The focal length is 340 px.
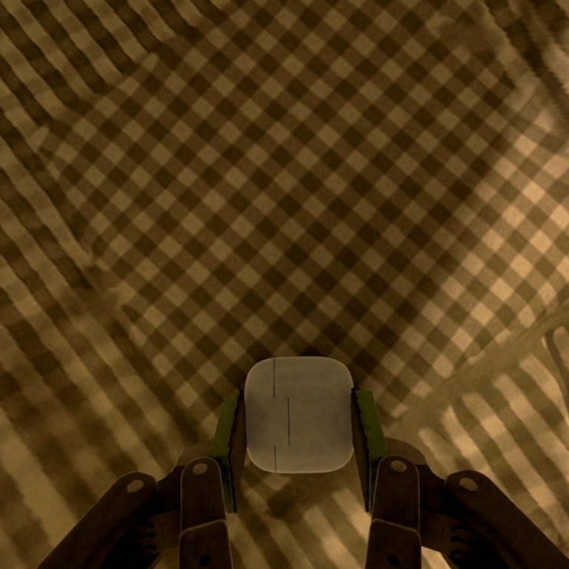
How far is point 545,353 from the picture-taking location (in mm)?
194

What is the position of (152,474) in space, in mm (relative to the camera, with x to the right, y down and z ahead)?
(-65, 94, 171)

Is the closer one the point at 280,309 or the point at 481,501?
the point at 481,501

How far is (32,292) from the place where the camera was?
0.179 metres

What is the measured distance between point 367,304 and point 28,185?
0.641 ft

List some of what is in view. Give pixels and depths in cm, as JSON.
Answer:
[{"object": "white rounded case", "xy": [293, 430], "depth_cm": 14.5}]

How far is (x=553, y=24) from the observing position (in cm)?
17.9

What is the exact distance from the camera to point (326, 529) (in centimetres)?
18.3

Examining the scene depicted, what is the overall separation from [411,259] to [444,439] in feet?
0.329

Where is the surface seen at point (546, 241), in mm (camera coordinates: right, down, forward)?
(140, -23, 184)

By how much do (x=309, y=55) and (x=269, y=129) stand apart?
0.048 m

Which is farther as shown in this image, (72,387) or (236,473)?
(72,387)

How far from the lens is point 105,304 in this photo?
0.600ft

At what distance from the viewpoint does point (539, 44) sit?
0.600ft

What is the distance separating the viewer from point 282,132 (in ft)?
0.621

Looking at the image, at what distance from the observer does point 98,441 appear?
0.554 ft

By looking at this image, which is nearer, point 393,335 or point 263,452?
point 263,452

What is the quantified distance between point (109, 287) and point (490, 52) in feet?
0.806
